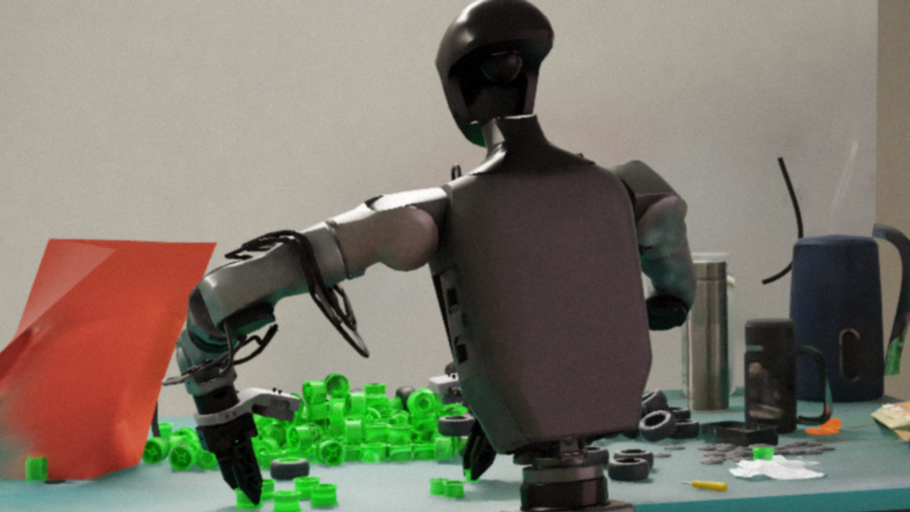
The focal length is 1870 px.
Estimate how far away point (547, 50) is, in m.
2.004
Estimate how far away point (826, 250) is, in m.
2.811
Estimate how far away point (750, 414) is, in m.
2.572
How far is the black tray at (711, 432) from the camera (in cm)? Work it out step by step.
Physical size ~ 11.0 cm
Edge pixels: (700, 429), (778, 438)
Apparent size = sqrt((778 - 700)**2 + (438 - 429)**2) = 79 px
Depth = focal length * physical size / apparent size = 1870 * 11.0 / 79 = 260.4 cm
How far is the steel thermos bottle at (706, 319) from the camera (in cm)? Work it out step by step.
Physical size ~ 22.5 cm
Edge pixels: (705, 260), (708, 411)
Apparent size = sqrt((708 - 705)**2 + (411 - 260)**2) = 151 px
Depth = focal length * physical size / apparent size = 1870 * 22.5 / 151 = 278.6 cm
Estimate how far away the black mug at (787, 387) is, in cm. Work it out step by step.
Physical size ~ 12.0 cm
Edge pixels: (787, 346), (789, 433)
Apparent size = sqrt((789 - 787)**2 + (433 - 346)**2) = 87 px
Depth = focal length * physical size / apparent size = 1870 * 12.0 / 87 = 257.9 cm
